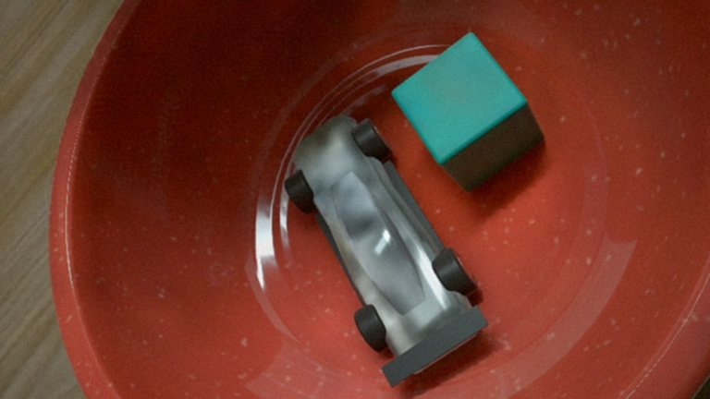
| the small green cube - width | 2.5cm |
